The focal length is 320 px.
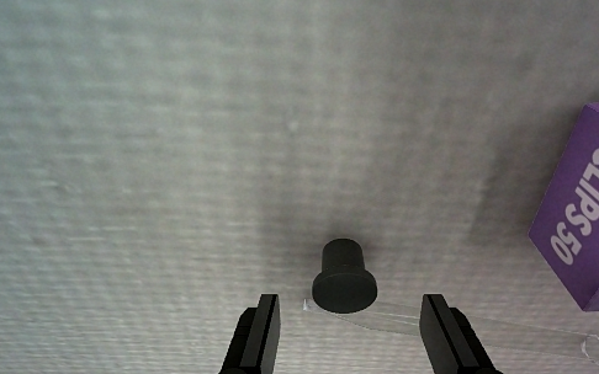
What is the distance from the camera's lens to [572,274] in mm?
123

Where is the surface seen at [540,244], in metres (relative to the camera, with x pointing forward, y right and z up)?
(0.143, 0.115, -0.027)

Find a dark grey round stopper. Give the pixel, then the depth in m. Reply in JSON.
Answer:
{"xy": [346, 297], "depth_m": 0.146}

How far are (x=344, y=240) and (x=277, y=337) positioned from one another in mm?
54

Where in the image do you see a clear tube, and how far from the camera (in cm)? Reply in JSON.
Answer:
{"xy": [584, 345], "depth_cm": 18.9}

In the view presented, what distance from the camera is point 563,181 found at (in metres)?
0.126

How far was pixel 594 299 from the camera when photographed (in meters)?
0.113

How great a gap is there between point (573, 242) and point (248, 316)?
135mm

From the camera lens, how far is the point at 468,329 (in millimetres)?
114

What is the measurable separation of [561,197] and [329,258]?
0.105m

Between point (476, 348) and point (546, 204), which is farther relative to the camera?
point (546, 204)

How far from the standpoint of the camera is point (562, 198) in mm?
127

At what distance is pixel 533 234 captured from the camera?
0.486 feet

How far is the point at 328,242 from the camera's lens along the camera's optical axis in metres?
0.163

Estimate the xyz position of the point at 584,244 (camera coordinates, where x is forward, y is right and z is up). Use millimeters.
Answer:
(115, 112, -23)

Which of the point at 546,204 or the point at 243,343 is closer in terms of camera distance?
the point at 243,343

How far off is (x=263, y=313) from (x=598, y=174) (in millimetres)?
135

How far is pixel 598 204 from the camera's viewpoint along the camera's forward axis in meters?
0.108
